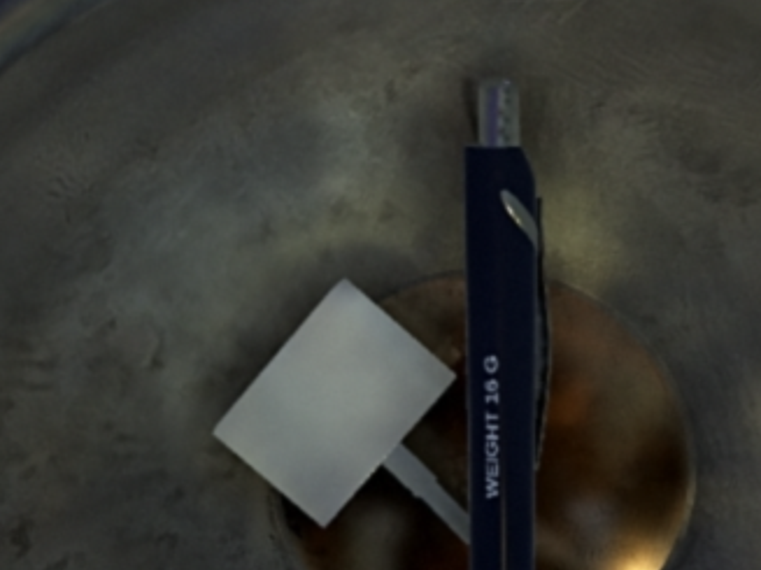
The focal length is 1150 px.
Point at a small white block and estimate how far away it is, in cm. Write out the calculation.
Pixel: (326, 405)
Opposite edges: (313, 518), (444, 364)
Size in the image = sqrt((444 - 313)**2 + (518 - 364)**2) = 202 px
True size ~ 3.6 cm
Depth = focal length * true size / size in the image = 1150 * 3.6 / 202 = 20.5 cm
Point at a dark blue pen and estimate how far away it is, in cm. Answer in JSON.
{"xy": [506, 417], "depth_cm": 18.7}
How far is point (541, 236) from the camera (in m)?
0.18
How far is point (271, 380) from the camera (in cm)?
20.3
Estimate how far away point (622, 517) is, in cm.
22.5
